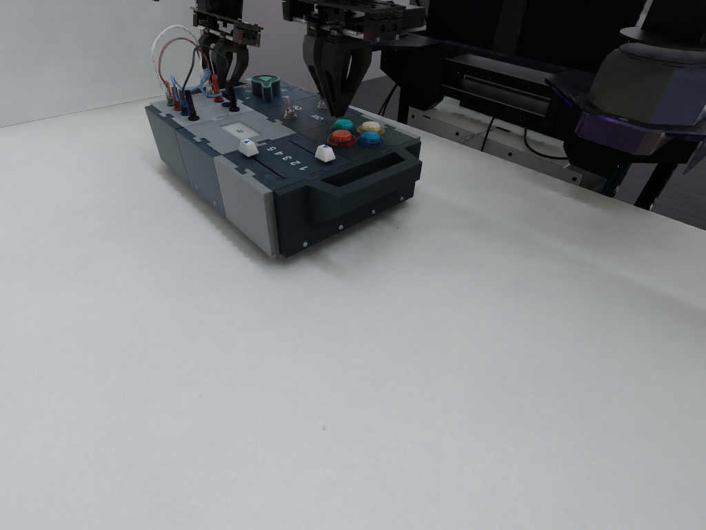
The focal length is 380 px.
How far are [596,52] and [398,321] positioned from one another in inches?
23.45

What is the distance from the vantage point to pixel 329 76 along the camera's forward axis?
0.409 metres

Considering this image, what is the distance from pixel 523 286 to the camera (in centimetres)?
39.7

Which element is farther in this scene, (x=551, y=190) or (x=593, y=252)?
(x=551, y=190)

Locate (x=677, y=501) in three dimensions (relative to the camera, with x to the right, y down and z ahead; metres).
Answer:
(0.208, 0.151, 0.247)

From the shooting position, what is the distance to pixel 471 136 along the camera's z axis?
0.867 meters

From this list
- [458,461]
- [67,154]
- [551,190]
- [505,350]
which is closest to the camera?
[458,461]

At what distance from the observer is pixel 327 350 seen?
0.328m

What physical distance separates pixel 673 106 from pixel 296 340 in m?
0.495

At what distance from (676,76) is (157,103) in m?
0.631

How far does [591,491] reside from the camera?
9.83 inches

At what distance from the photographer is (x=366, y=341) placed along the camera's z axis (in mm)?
337

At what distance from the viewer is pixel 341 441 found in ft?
0.883

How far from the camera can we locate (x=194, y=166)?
46.5cm

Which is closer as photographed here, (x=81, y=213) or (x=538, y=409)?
(x=538, y=409)

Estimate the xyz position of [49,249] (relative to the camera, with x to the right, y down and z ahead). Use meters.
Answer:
(-0.329, -0.017, 0.418)

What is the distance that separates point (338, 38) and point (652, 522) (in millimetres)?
450
